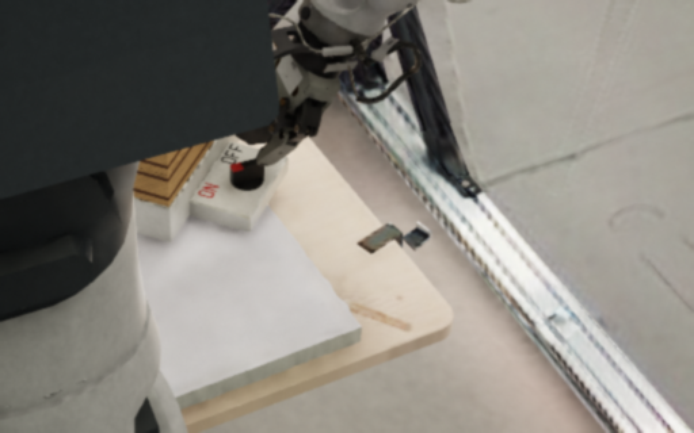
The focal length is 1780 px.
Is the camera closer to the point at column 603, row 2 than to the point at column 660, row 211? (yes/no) no
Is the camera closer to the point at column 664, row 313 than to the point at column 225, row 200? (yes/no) no
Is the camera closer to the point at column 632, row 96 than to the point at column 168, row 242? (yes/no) no
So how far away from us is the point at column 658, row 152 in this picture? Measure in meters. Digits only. 2.91
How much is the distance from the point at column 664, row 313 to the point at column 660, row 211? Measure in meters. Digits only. 0.23
